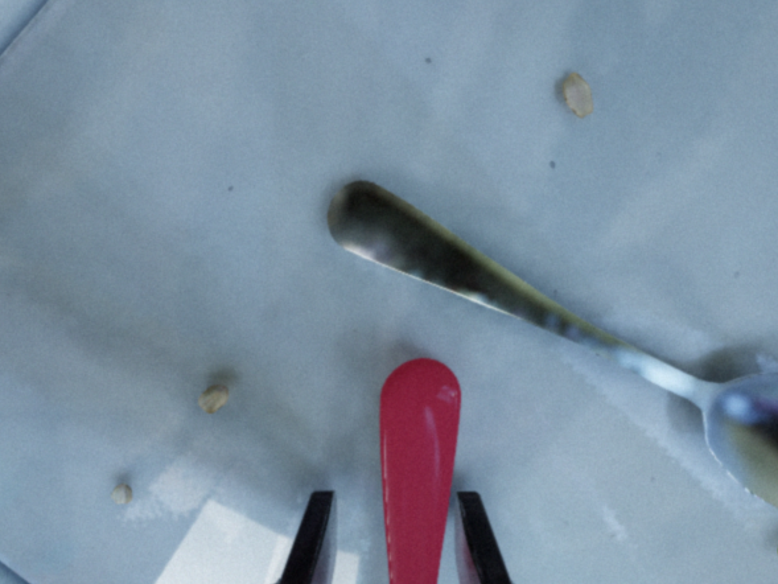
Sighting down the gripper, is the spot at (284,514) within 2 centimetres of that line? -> no
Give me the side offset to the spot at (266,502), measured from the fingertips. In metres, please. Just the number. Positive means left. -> +0.041
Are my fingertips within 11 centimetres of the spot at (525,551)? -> yes
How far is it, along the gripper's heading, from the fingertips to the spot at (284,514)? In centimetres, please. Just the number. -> 0.7
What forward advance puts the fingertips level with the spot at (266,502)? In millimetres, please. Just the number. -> 6
